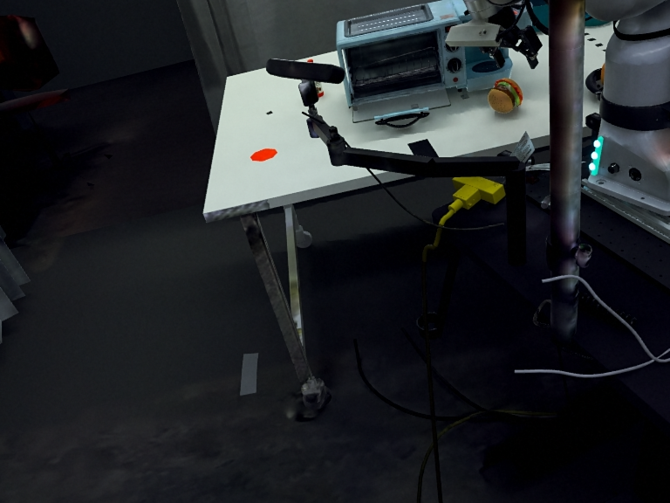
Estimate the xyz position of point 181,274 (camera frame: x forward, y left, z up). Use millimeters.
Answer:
(2535, 663, -100)

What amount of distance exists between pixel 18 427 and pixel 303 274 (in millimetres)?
1135

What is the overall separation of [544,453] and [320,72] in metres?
1.144

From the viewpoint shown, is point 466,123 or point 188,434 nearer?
point 466,123

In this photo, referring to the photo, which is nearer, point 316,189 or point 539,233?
point 539,233

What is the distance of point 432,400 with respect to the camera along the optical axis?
47.51 inches

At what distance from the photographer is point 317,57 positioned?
2.065 m

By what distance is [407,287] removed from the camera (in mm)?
2170

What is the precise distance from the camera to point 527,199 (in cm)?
112.5

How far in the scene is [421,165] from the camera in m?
0.862

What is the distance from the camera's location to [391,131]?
4.914ft

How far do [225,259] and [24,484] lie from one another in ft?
3.653

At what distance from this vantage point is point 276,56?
235.0 centimetres

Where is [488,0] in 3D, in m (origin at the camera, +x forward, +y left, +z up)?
(1.099, -0.286, 0.468)

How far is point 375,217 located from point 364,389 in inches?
36.97

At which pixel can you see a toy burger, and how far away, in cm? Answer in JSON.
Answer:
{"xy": [506, 93], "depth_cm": 140.3}

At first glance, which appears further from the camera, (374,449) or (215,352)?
(215,352)

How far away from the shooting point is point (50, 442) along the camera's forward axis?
1933 millimetres
